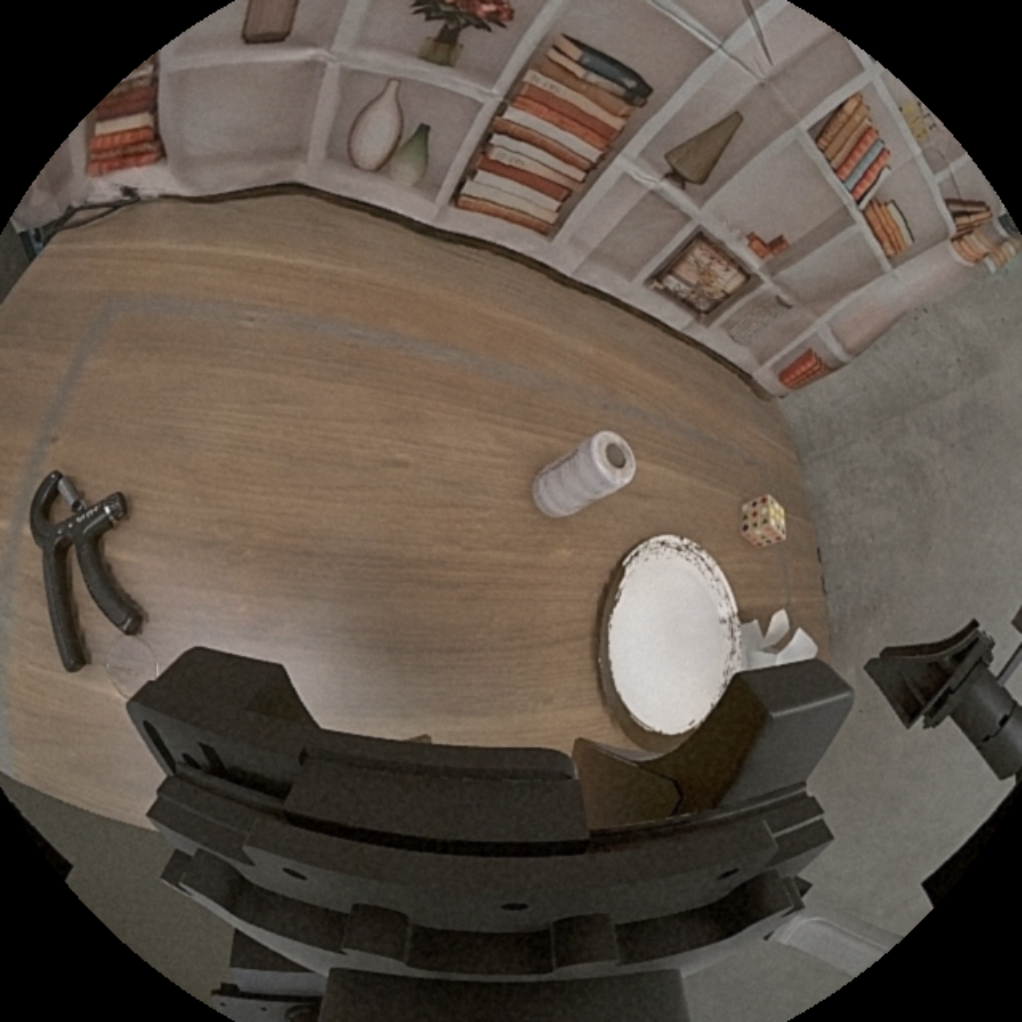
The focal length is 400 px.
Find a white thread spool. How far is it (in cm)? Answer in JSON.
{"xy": [561, 494], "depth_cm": 35.1}
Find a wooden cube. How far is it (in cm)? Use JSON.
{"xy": [759, 516], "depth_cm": 53.8}
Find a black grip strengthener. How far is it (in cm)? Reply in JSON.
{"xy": [99, 583], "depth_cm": 17.1}
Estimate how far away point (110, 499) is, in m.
0.191
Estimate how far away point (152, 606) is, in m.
0.206
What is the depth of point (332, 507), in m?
0.299
